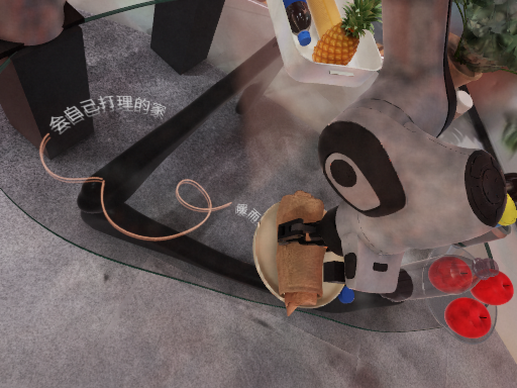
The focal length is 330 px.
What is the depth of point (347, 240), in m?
0.405
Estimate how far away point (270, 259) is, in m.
0.585
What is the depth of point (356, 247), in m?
0.391
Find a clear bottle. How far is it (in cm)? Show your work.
Location: (443, 279)
Endpoints: (436, 256), (441, 295)
Apparent size = √((441 - 436)² + (295 - 256)²) = 39 px
True size ≈ 6.3 cm
Depth = focal length × true size / apparent size = 330 × 6.3 / 39 = 53.3 cm
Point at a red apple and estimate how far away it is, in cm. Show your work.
Location: (475, 321)
Endpoints: (454, 332), (482, 304)
Apparent size = √((482 - 454)² + (332 - 304)²) = 40 px
True size ≈ 7.7 cm
Depth = focal length × true size / apparent size = 330 × 7.7 / 40 = 63.5 cm
